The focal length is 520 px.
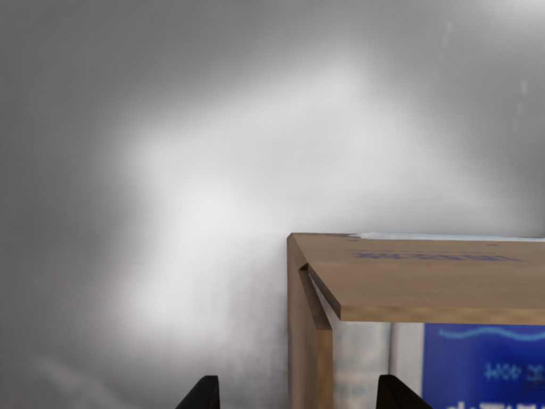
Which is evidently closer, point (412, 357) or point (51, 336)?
point (412, 357)

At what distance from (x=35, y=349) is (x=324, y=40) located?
0.563 feet

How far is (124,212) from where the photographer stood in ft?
0.696

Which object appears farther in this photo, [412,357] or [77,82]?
[77,82]

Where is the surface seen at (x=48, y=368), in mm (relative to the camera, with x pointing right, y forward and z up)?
(-91, 213, -67)

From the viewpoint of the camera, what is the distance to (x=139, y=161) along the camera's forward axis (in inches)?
8.35

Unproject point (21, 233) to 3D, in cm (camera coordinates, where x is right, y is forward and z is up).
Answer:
(-10.2, 21.2, -1.2)

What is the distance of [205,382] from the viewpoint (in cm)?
9.8

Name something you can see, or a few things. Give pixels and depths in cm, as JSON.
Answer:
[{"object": "brown cardboard box", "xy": [452, 294], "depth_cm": 7.4}]

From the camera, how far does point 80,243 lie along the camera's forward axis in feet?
0.697

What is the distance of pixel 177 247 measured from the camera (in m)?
0.212

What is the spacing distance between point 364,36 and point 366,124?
36mm

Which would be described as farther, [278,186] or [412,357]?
[278,186]

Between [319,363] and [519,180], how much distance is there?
0.579 feet

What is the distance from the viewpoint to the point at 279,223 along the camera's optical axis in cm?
21.2

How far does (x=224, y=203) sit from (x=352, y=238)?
0.186ft

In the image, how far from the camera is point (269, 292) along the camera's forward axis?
212 mm

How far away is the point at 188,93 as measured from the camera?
0.212 metres
